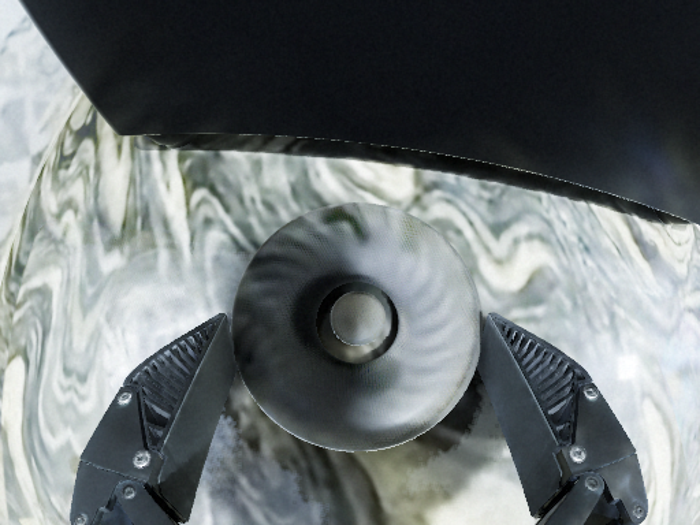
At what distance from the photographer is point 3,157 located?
144 mm

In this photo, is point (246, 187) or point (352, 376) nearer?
point (352, 376)

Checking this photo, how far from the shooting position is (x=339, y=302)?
0.128m

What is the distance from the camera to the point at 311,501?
127mm

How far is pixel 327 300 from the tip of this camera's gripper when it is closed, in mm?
16

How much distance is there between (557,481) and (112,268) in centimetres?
21.8

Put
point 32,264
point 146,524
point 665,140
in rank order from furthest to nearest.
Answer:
point 32,264
point 665,140
point 146,524

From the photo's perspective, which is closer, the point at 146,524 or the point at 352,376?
the point at 146,524

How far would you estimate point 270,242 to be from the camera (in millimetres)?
141

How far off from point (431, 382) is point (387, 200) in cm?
9.4

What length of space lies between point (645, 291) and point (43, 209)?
417mm

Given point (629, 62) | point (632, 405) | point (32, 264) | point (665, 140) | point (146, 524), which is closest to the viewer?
point (146, 524)

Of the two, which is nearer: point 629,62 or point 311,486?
point 629,62

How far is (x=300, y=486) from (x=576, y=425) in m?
0.117

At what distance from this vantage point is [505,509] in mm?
123

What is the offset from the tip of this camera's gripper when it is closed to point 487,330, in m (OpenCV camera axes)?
(0.050, 0.005, -0.028)

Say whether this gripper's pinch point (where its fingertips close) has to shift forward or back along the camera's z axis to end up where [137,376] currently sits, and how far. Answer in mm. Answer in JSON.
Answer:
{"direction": "back", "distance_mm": 59}

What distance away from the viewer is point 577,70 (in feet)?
0.270

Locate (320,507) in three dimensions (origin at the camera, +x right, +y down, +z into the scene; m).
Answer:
(-0.013, 0.112, 0.126)

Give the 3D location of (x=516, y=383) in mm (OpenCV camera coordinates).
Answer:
(53, 39, 95)

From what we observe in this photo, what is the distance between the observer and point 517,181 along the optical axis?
0.583ft

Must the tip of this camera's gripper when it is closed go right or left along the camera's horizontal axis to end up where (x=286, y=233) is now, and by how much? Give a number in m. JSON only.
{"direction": "left", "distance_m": 0.030}

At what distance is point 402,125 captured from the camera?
13.0cm

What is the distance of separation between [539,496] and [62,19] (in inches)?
9.00

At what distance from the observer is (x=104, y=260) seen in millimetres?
162

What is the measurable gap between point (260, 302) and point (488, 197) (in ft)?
0.430

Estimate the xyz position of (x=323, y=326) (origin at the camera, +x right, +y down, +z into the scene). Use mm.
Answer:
(-12, 29, 152)
